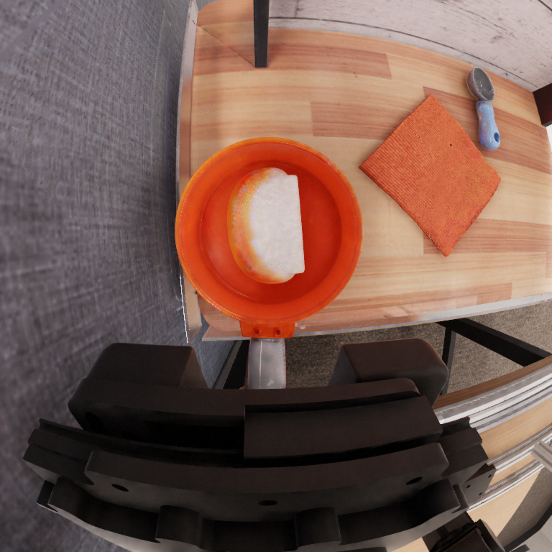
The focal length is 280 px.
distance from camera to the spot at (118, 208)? Approx. 14.1 cm.
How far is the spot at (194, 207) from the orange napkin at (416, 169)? Approx. 16.6 cm.
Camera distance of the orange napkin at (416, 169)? Approx. 18.7 cm.
